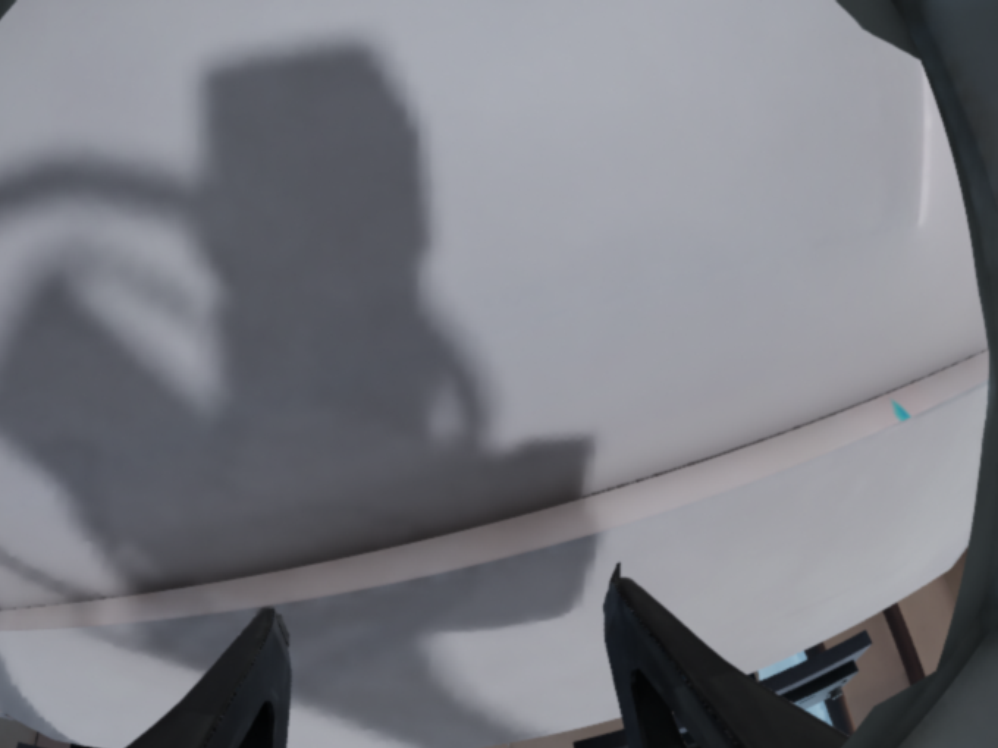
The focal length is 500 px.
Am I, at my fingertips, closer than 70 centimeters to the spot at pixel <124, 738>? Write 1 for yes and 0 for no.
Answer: 1
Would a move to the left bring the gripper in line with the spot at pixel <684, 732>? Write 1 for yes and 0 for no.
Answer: 0
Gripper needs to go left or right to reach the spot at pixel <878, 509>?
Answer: Right.
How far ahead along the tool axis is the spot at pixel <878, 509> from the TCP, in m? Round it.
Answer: Roughly 0.03 meters ahead of the tips.
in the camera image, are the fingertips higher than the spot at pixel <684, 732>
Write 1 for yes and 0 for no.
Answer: 1.
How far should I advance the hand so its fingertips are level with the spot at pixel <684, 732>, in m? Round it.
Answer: Estimated 0.05 meters.
